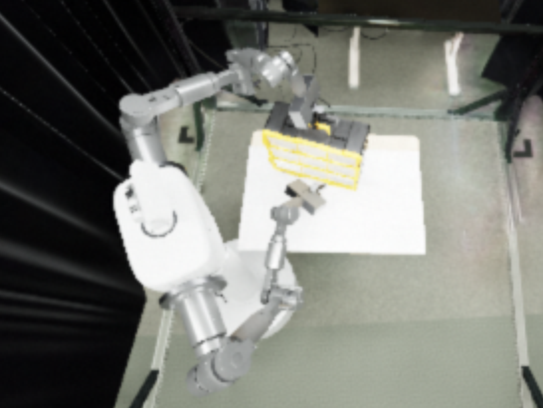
point (x=76, y=134) depth value:
206 cm
point (x=400, y=178) depth value:
164 cm
point (x=408, y=341) depth value:
195 cm
point (x=237, y=375) depth value:
92 cm
point (x=492, y=357) depth value:
184 cm
point (x=430, y=56) depth value:
265 cm
3D distance between point (x=237, y=375) and point (x=400, y=178):
111 cm
camera range to point (x=132, y=235):
106 cm
